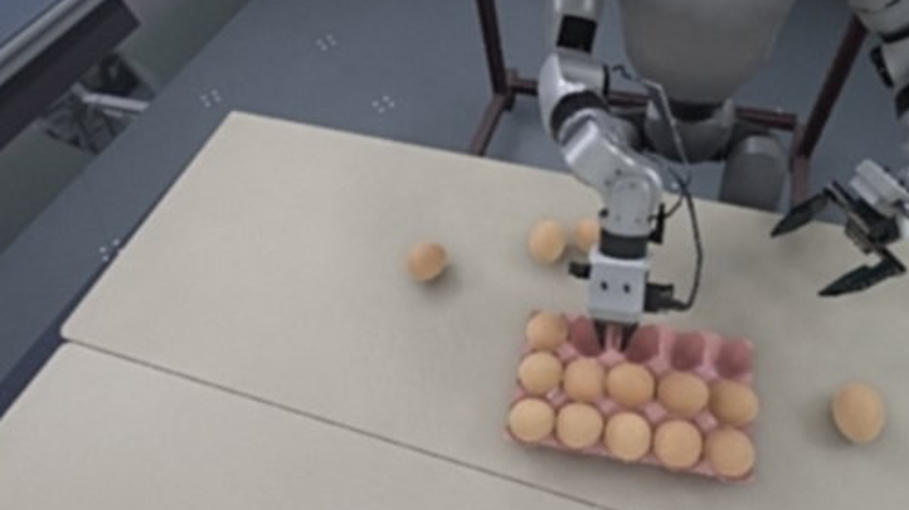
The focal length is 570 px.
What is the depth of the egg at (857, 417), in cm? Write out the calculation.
Physical span ≈ 5.2 cm
Opposite edges: (857, 384), (857, 440)
Apparent span = 440 − 384 = 56 px
Depth = focal length × physical span / apparent span = 570 × 5.2 / 56 = 52.9 cm
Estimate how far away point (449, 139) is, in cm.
191.9
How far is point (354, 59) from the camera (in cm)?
220.7
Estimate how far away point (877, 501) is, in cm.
53.8
